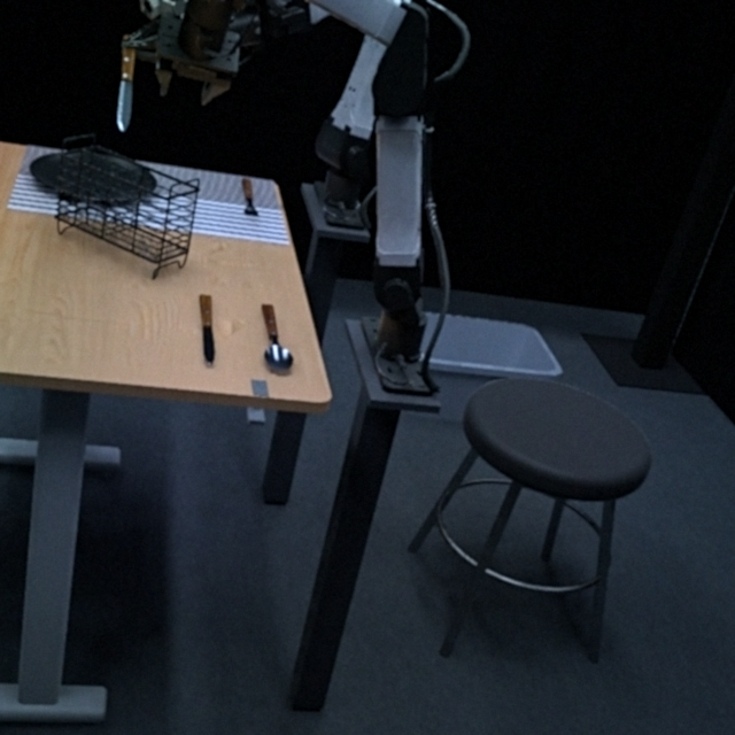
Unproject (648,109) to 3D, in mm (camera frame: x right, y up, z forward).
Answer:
(764, 702, 2932)

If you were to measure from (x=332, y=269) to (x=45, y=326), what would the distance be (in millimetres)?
714

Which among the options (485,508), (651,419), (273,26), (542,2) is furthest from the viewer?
(651,419)

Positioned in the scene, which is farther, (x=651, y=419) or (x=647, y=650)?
(x=651, y=419)

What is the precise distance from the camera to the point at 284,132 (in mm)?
2759

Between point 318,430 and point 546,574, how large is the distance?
2.101 ft

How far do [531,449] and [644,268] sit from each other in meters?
1.516

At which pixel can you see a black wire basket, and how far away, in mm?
(75,211), 1592 mm

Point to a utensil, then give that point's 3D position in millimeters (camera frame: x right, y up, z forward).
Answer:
[125,109], at (-341, 364, 1520)

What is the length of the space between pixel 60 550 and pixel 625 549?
1345 millimetres

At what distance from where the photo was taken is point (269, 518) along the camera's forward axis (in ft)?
7.218

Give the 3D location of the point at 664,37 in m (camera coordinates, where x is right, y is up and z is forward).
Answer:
(0.774, 0.861, 2.809)

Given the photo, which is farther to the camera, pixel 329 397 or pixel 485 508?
pixel 485 508

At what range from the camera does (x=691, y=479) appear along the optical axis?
2711mm

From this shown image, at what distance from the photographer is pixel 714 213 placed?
3.002m

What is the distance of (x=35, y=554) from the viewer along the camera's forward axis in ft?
4.829

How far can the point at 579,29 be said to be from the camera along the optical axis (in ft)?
9.158

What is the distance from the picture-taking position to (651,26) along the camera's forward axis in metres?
2.790

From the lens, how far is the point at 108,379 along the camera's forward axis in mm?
1304
